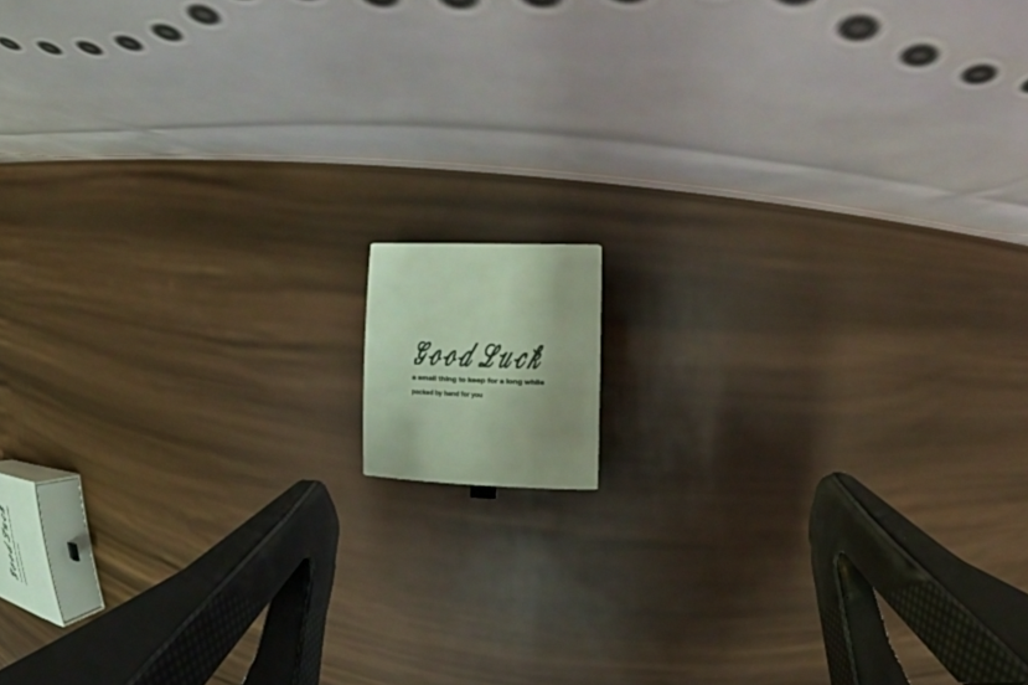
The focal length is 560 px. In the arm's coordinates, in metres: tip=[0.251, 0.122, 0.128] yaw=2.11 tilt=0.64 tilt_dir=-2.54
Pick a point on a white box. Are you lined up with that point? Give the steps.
White box: pixel (447, 401)
Spot straight below the gripper: (580, 447)
Gap right in the picture ≈ -0.042 m
Gap up in the picture ≈ 0.013 m
Picture right, in the arm's axes = (cos(yaw), sin(yaw)) = (cos(2.11), sin(2.11)) = (-0.513, 0.858)
Picture up, in the arm's axes = (-sin(yaw), cos(yaw)) = (-0.858, -0.513)
Move = gap right × picture right + gap up × picture up = -0.042 × (-0.513, 0.858) + 0.013 × (-0.858, -0.513) = (0.010, -0.043) m
Goal = tip + move = (0.251, 0.122) + (0.010, -0.043) = (0.261, 0.079) m
Length of the move = √(0.010² + (-0.043)²) = 0.044 m
Lined up (within 0.02 m)? 0.044 ≥ 0.02, so no
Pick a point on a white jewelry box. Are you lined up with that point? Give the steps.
White jewelry box: pixel (14, 494)
Spot straight below the gripper: (580, 447)
Gap right in the picture ≈ -0.287 m
Gap up in the picture ≈ -0.057 m
Picture right, in the arm's axes = (cos(yaw), sin(yaw)) = (cos(2.11), sin(2.11)) = (-0.513, 0.858)
Picture up, in the arm's axes = (-sin(yaw), cos(yaw)) = (-0.858, -0.513)
Move = gap right × picture right + gap up × picture up = -0.287 × (-0.513, 0.858) + (-0.057) × (-0.858, -0.513) = (0.196, -0.217) m
Goal = tip + move = (0.251, 0.122) + (0.196, -0.217) = (0.447, -0.095) m
Length of the move = √(0.196² + (-0.217)²) = 0.292 m
Lined up (within 0.02 m)? 0.292 ≥ 0.02, so no
